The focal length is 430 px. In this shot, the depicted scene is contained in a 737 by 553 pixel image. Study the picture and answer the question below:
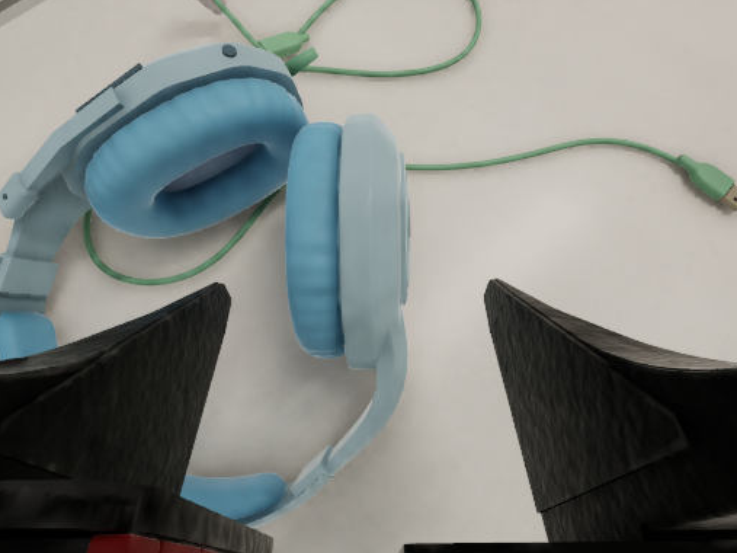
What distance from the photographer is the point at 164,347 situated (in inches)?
4.35

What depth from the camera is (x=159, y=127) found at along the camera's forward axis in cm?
16.2

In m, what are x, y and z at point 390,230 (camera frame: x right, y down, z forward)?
(0.008, -0.017, 0.159)

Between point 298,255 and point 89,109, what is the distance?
9.9 centimetres

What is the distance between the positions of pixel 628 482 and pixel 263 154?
19.9 centimetres

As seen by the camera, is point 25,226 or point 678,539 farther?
point 25,226

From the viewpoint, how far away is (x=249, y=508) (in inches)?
6.97

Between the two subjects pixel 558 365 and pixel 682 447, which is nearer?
pixel 682 447

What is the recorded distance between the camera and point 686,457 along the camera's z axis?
0.062 m

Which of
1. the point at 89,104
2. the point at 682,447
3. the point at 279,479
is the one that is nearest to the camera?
the point at 682,447

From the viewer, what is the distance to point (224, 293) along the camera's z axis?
5.96 inches

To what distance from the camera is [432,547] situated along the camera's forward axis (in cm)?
7.1

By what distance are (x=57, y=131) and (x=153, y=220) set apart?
1.99 inches

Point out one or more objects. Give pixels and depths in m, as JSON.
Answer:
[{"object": "light blue headphones", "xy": [353, 223], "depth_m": 0.154}]

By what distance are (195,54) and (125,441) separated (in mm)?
143

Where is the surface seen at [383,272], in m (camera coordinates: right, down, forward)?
(0.005, -0.001, 0.157)

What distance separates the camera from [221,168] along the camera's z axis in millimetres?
223

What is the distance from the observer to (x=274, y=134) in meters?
0.188
